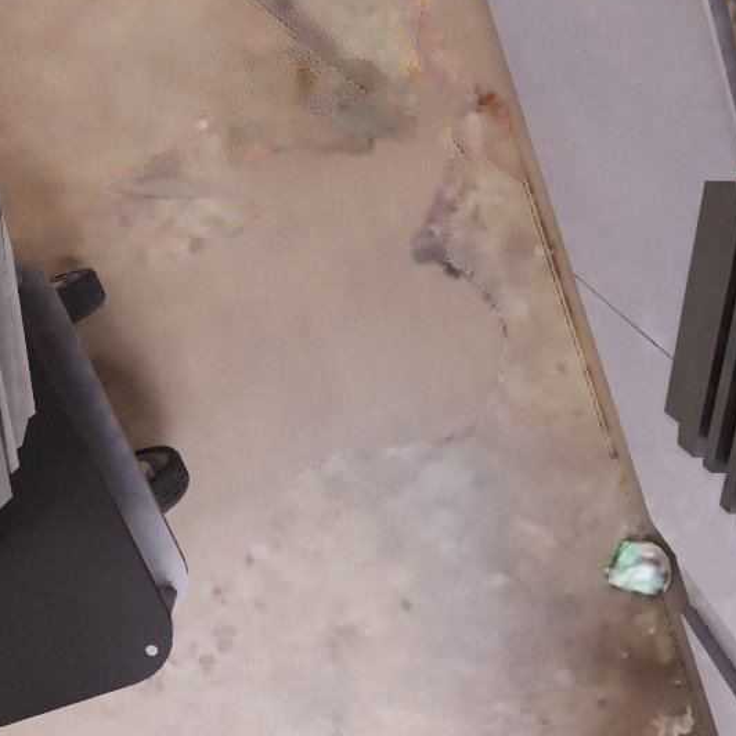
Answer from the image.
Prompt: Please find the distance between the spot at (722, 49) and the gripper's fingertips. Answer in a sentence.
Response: From the fingertips, the distance to the spot at (722, 49) comes to 41.5 centimetres.

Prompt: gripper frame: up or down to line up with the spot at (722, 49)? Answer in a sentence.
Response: To aim directly at the spot at (722, 49), the end effector must shift, in its own frame, down.

